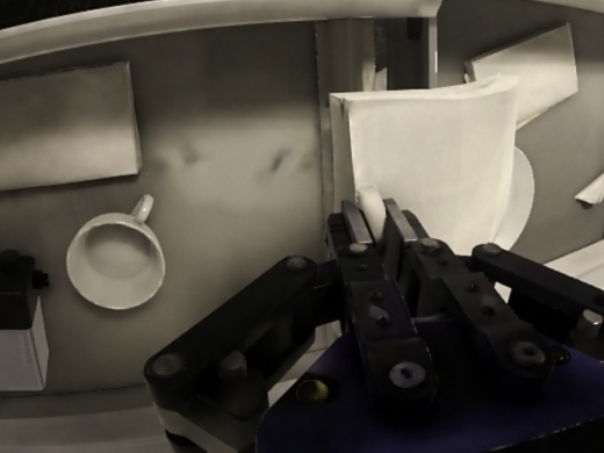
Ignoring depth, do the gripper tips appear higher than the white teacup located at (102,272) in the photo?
yes

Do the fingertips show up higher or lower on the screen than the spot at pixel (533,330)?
higher

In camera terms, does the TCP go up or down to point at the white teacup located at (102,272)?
down

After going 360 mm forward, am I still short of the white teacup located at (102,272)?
no

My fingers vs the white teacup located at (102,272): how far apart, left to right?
227 mm to the left

